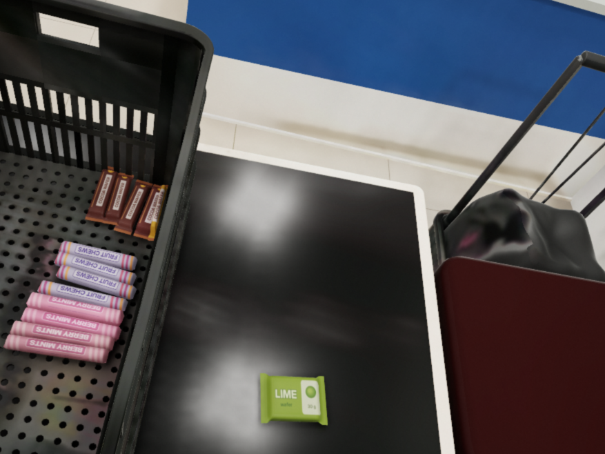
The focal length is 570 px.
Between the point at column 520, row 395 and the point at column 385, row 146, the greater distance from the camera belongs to the point at column 385, row 146.
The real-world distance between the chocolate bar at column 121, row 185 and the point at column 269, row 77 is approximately 128.1 centimetres.
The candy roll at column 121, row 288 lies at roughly 80.8 centimetres from the camera.
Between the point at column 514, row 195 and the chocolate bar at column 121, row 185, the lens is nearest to the chocolate bar at column 121, row 185.
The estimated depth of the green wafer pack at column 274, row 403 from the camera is 78.0 centimetres.
